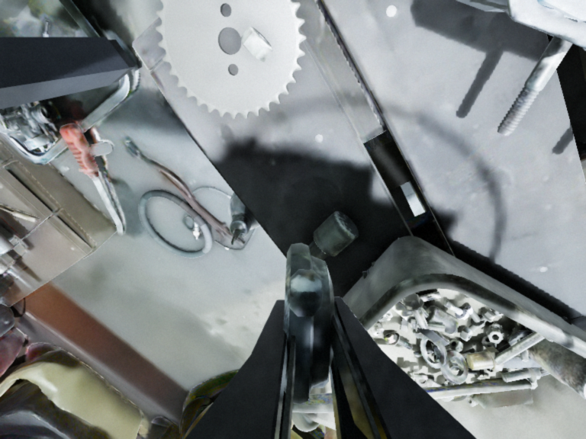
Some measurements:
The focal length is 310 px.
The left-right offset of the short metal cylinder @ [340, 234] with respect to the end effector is 0.8 inches to the right.
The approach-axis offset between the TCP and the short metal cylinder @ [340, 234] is 2.6 inches.
